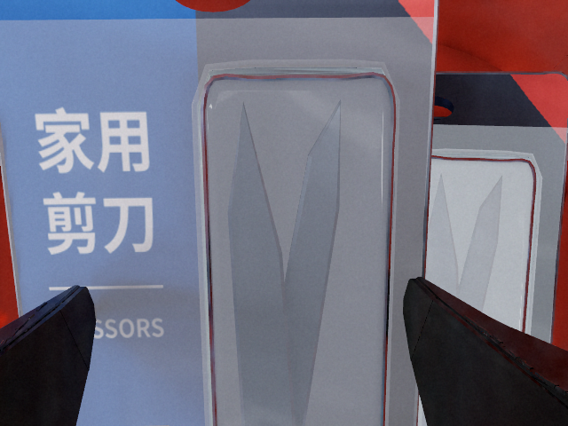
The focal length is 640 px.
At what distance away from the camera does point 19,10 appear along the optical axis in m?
0.135

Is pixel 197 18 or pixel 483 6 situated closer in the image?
pixel 197 18

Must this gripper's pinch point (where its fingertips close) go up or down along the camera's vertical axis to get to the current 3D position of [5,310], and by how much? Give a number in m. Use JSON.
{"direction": "down", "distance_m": 0.032}

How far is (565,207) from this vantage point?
367mm

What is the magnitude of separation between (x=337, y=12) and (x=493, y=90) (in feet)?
0.361

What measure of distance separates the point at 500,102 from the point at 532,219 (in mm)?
43

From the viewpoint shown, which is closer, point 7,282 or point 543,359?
point 543,359

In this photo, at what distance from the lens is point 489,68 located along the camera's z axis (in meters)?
0.375

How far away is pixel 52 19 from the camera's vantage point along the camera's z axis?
0.445 ft

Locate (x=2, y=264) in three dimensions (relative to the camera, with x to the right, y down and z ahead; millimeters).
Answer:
(-131, 24, 299)

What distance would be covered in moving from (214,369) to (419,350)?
0.046 metres

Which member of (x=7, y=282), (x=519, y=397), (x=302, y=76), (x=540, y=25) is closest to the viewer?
(x=519, y=397)

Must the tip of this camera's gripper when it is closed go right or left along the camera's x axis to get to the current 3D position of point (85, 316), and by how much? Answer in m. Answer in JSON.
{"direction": "left", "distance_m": 0.036}

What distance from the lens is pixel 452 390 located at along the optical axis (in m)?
0.117

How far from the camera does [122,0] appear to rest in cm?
13.5

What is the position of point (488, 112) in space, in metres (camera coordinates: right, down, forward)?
(0.073, -0.036, 0.229)

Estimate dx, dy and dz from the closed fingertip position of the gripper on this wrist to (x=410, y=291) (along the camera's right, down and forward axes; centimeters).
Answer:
(3.6, 0.4, 0.2)

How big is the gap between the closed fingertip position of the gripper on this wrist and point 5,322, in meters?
0.208

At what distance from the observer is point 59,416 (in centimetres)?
12.4

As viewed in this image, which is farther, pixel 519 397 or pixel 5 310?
pixel 5 310

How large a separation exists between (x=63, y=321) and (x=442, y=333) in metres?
0.073

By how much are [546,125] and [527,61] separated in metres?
0.123

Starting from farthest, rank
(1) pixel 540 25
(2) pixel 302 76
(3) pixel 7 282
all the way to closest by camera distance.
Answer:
(3) pixel 7 282 → (1) pixel 540 25 → (2) pixel 302 76

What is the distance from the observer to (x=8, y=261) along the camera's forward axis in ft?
0.992

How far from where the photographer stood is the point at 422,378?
136 mm

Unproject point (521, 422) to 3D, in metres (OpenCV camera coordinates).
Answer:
(0.033, 0.029, 0.089)

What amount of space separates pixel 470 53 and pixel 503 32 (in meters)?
0.062
